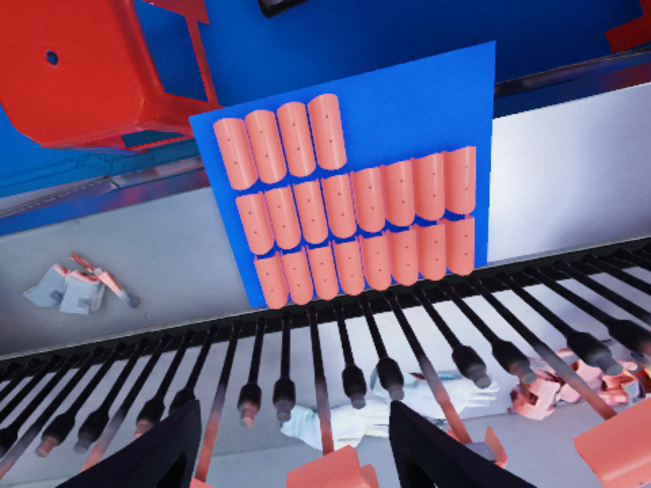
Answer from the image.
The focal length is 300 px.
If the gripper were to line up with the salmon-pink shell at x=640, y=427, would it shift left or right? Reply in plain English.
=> I'd say right.
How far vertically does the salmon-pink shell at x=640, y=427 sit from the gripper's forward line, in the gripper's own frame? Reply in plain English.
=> That's 10 centimetres down, gripper frame.
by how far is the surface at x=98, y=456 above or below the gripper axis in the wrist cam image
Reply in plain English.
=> That's 20 centimetres down, gripper frame.
